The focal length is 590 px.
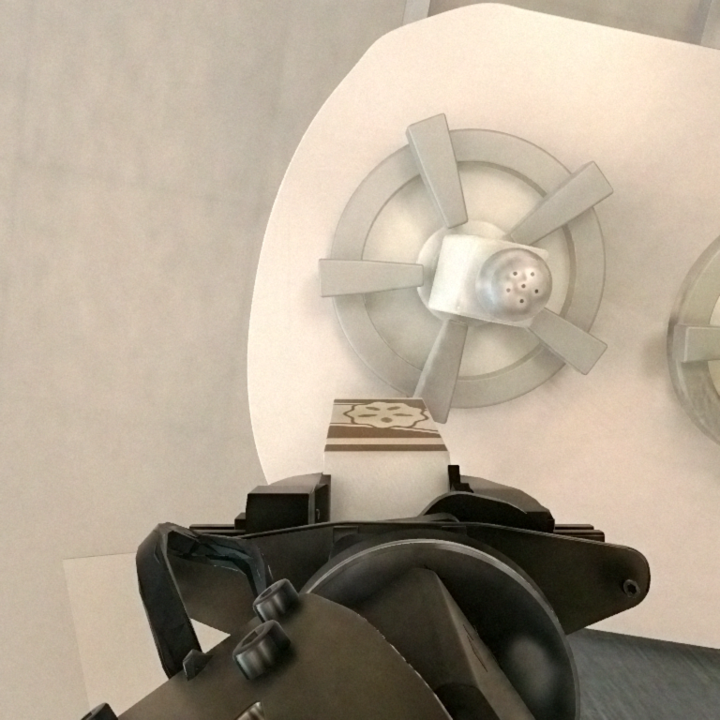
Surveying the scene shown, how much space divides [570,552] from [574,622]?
0.046ft

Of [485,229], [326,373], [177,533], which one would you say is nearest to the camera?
[177,533]

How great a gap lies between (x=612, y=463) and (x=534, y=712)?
0.252 metres

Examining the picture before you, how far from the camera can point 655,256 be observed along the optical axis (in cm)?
28.7

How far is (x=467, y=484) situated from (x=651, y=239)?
7.75 inches

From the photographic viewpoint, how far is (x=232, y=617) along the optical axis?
120 mm

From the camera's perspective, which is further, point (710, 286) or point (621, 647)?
point (621, 647)

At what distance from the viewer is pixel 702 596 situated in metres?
0.315

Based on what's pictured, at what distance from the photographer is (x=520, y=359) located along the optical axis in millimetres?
292

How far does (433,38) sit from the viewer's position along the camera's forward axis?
0.887 ft

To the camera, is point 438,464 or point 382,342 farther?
point 382,342

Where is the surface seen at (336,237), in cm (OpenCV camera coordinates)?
(-1.1, -5.7, 27.5)

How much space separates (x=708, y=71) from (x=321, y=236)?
196 mm

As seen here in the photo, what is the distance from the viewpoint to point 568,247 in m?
0.284

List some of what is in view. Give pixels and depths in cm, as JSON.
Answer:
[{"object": "container", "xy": [462, 283], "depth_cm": 21.9}]

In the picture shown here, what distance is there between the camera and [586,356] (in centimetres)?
27.1

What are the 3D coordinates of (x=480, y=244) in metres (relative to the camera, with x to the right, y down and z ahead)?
(0.044, -0.042, 0.215)

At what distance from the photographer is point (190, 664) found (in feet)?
0.205
